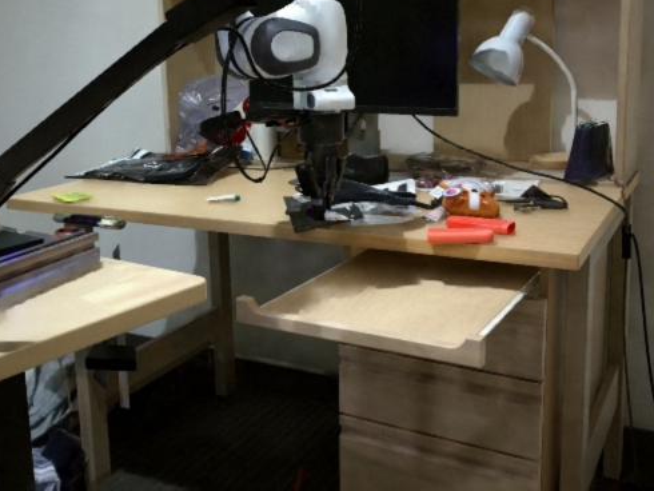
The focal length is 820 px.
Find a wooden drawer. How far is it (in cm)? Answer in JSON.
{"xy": [519, 420], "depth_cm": 139.6}
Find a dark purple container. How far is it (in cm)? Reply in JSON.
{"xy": [597, 152], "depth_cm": 176.0}
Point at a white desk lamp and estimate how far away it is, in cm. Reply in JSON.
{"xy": [509, 55], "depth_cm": 182.1}
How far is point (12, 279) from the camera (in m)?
0.911
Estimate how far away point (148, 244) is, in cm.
269.1
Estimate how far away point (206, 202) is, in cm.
169.8
